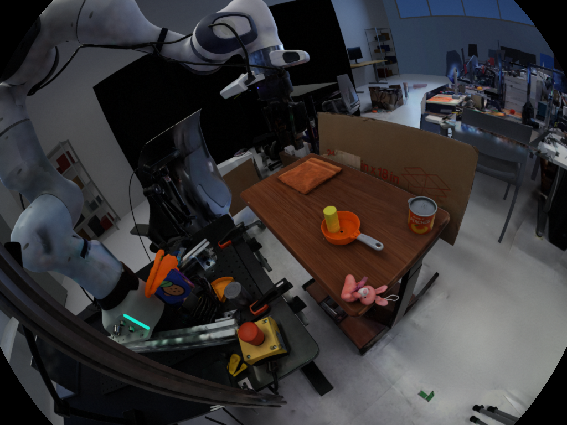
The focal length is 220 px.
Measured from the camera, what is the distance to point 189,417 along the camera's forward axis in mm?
273

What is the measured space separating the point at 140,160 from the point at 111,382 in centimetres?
75.5

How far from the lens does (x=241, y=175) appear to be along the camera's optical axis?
1.98 m

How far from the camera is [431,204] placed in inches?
15.67

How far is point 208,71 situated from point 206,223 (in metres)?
0.79

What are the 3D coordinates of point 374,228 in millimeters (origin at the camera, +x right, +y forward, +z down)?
(210, 470, 38)

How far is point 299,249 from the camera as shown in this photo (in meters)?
0.50

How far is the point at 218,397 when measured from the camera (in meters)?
0.20

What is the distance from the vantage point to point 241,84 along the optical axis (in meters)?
0.30

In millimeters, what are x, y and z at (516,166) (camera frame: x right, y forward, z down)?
(1440, 751, -283)

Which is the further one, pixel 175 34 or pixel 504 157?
pixel 504 157

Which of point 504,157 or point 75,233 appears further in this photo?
point 504,157

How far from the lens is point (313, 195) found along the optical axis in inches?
25.19

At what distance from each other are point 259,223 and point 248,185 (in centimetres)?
52.3

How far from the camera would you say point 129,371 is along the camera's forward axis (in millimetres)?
115

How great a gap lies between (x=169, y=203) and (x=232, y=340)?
0.53 m

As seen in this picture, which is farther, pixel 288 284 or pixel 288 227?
pixel 288 227
